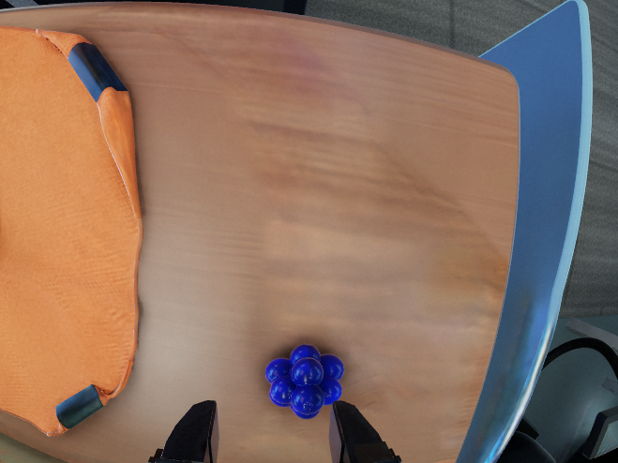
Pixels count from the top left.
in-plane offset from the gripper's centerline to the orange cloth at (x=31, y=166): left: 156 millimetres / up: 125 millimetres
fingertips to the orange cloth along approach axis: 48 millimetres
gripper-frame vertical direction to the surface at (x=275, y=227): up
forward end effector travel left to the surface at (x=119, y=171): 43 millimetres
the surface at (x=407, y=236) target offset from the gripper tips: right: 78 millimetres / up: 82 millimetres / forward: 51 millimetres
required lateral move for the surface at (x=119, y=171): left
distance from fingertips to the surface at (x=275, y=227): 102 millimetres
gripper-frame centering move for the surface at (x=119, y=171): left: 88 millimetres / up: 120 millimetres
